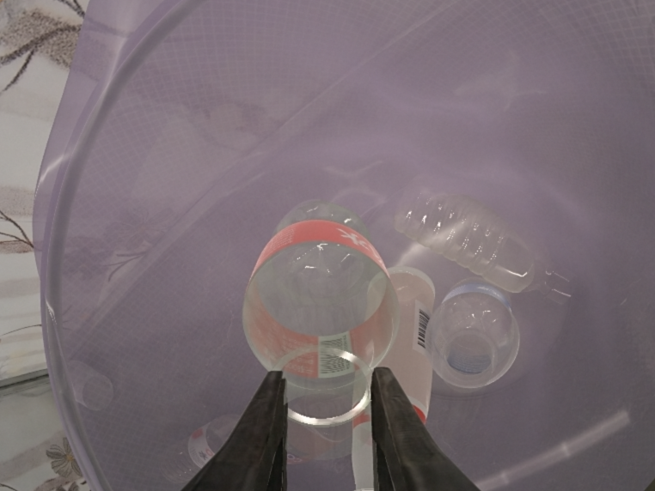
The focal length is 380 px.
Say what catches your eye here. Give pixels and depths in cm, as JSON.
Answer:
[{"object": "clear plastic bottle", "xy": [320, 323], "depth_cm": 11.2}]

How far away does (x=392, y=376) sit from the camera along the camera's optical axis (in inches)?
3.61

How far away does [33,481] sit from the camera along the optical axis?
53.6cm

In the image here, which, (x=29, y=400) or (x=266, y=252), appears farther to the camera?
(x=29, y=400)

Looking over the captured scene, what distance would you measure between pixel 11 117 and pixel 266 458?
312 mm

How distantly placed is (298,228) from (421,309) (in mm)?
153

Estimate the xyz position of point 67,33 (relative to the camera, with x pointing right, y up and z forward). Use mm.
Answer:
(-181, 146, 187)

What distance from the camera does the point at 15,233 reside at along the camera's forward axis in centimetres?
31.9

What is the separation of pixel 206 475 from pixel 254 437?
1.4cm

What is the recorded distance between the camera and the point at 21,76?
18.9 centimetres

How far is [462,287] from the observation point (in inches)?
10.34

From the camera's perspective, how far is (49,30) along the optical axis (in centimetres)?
17.5

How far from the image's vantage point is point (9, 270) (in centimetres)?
35.9

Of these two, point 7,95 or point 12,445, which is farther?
point 12,445

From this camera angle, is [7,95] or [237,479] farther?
[7,95]

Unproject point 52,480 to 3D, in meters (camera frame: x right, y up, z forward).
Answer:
(-0.634, -0.530, 0.577)

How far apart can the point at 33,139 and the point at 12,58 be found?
8.8 cm

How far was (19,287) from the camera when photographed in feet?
1.317
